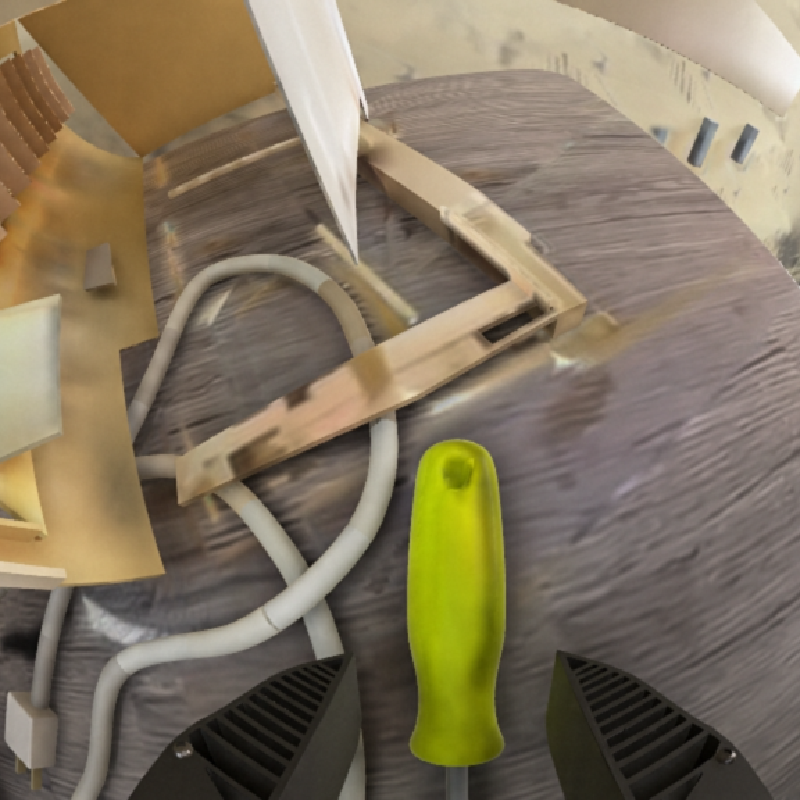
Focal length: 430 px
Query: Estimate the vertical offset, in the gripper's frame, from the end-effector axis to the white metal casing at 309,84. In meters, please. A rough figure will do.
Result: up: 0.18 m
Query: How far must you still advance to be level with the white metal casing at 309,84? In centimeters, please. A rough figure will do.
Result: around 4 cm
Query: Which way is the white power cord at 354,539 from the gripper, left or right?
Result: left
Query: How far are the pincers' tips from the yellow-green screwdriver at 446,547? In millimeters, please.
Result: around 37 mm
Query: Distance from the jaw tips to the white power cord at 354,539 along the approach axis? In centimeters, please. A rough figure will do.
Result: around 3 cm
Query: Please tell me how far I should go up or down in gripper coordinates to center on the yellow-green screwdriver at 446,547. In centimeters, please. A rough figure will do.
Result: up: 3 cm
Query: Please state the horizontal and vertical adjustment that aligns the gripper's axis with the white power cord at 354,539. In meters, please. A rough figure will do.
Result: left: 0.03 m and up: 0.03 m
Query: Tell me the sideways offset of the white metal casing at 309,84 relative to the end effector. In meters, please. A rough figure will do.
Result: left: 0.05 m
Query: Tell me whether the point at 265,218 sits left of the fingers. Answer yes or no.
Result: yes
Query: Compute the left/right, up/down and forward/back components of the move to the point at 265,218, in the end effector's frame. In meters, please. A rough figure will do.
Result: left: 0.11 m, up: 0.16 m and forward: 0.12 m
